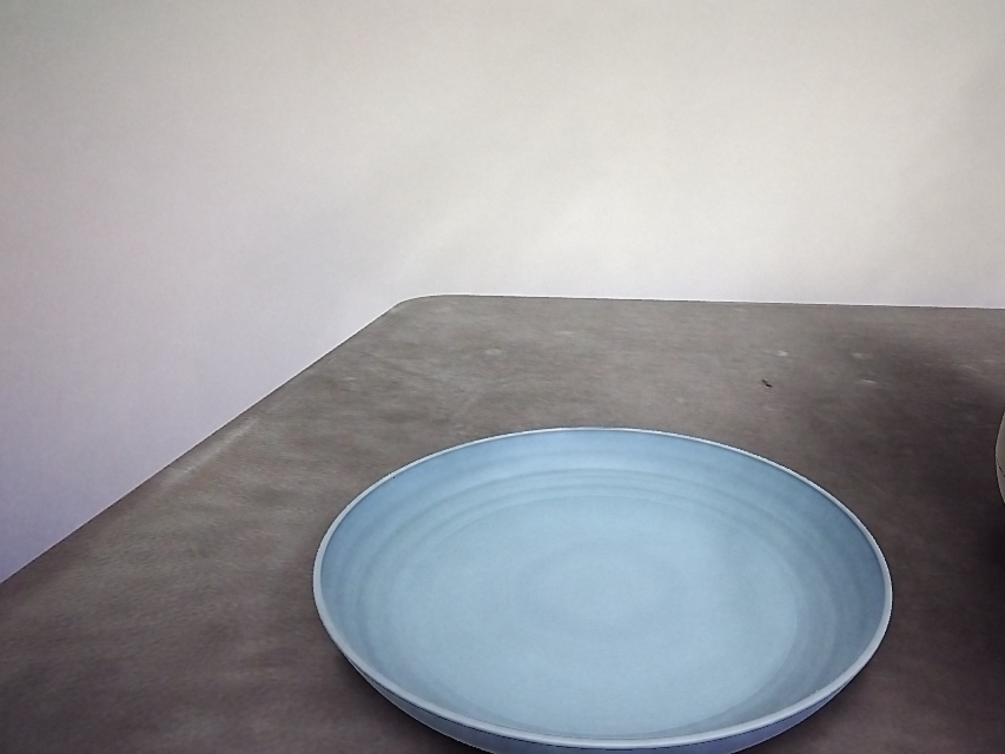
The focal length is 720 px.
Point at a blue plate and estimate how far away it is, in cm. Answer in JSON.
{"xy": [609, 530], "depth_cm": 30.6}
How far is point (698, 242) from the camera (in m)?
0.76
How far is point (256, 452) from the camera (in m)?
0.39
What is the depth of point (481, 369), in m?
0.53
